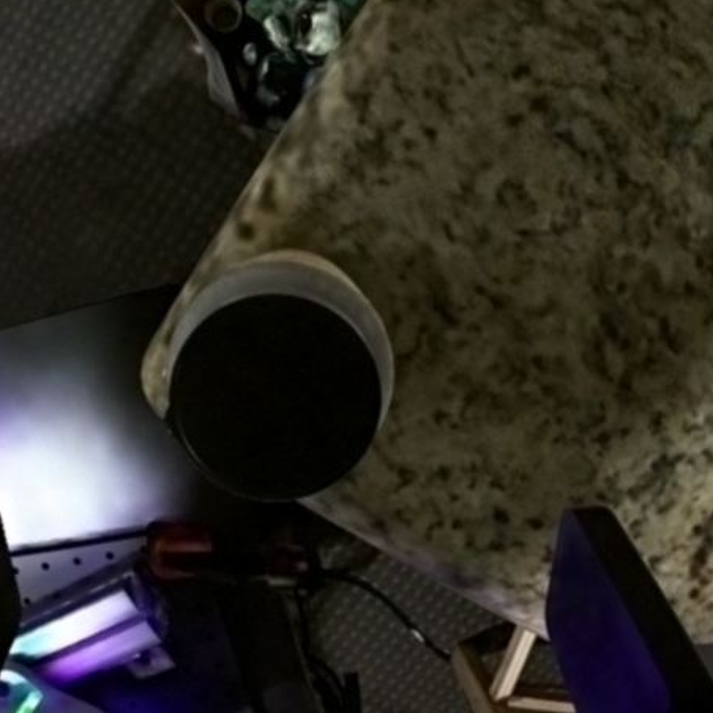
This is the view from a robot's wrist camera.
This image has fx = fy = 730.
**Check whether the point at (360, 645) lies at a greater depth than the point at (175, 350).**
yes

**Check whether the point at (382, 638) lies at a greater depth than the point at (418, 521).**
yes

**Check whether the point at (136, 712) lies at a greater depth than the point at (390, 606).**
no

